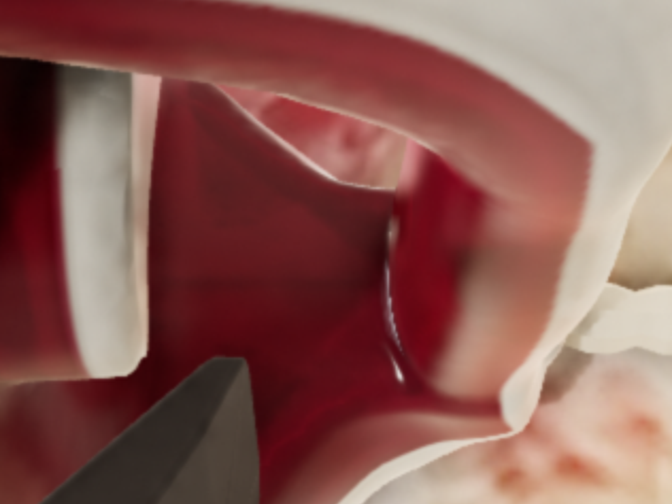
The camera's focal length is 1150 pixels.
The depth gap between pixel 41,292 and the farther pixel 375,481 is 96 mm.
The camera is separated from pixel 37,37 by 63 mm.
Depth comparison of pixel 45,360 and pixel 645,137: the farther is pixel 45,360.
